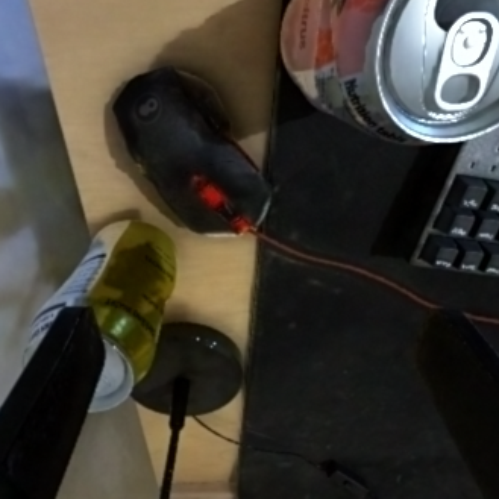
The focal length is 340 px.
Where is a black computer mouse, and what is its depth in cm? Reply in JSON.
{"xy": [158, 132], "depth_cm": 18.5}
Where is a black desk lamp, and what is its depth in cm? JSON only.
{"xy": [197, 364], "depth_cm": 30.6}
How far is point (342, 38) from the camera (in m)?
0.101
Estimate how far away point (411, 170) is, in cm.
23.5
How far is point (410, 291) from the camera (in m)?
0.291
